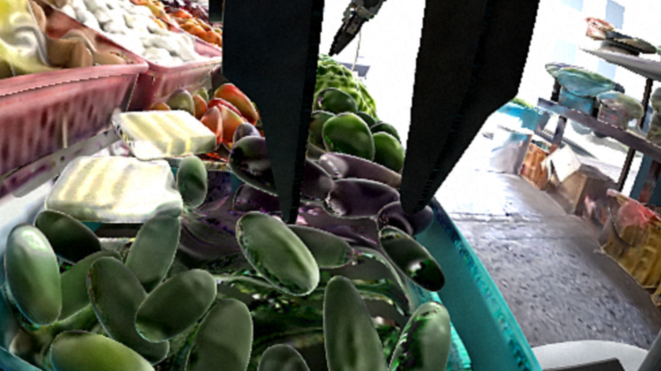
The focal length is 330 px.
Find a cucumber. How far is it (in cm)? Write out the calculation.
Pixel: (271, 249)
Endpoints: (258, 272), (295, 234)
Size in pixels = √((295 - 258)² + (272 - 234)²) = 53 px
Actual size ≈ 2.7 cm
Distance from the camera = focal length · actual size / size in pixels = 330 · 2.7 / 53 = 16.8 cm
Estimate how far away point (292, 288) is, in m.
0.152
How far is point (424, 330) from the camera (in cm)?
16.4
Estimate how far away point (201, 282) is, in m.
0.138
